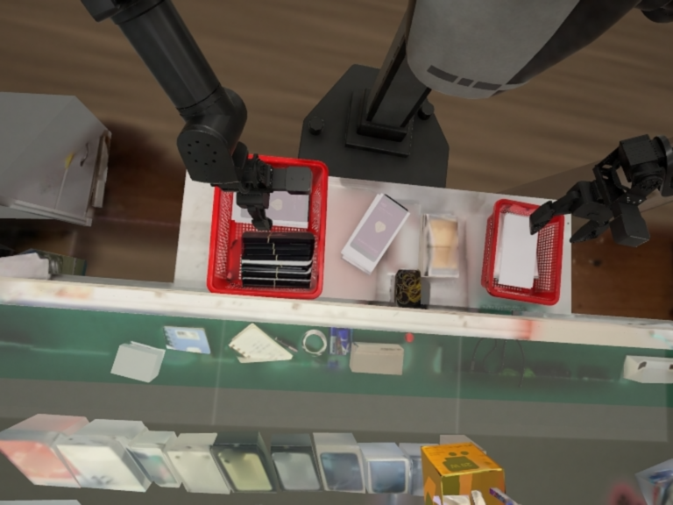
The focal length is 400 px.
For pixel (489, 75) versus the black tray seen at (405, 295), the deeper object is the black tray seen at (405, 295).
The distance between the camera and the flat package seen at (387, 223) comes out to 976 mm.
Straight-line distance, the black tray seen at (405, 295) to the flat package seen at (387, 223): 184 mm.
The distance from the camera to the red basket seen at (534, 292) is 1033 mm.
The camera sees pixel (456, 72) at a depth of 671 mm.
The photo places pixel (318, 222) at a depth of 904 mm.
